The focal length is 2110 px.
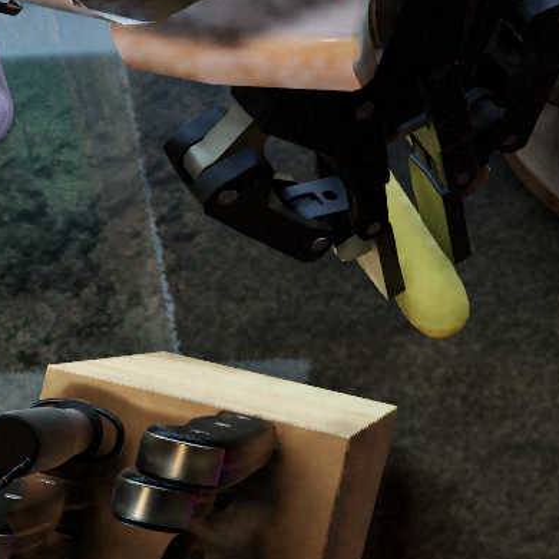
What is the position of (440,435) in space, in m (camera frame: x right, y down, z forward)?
(0.073, 0.071, 0.960)

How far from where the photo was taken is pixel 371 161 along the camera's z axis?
0.619 m

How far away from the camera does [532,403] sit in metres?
0.964

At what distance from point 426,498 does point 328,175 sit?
0.323 m

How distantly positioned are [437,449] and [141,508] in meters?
0.362

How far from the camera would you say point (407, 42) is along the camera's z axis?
1.845 ft

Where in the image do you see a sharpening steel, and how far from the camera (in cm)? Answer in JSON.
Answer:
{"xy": [3, 455], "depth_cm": 62.6}

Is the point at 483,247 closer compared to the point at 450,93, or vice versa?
the point at 450,93

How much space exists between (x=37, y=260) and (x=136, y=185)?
0.196 feet

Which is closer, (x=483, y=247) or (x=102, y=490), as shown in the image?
(x=102, y=490)

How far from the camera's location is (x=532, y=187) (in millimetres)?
991

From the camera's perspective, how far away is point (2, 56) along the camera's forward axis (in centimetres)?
104.4

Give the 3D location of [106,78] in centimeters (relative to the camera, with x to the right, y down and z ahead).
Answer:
(-8.5, -9.9, 103.8)

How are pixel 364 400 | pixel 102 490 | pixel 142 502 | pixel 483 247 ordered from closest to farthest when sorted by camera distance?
pixel 142 502, pixel 102 490, pixel 364 400, pixel 483 247

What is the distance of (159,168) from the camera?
1.017 meters

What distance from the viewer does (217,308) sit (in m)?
0.987

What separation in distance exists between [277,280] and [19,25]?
19.0cm

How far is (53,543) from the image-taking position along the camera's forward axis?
716 millimetres
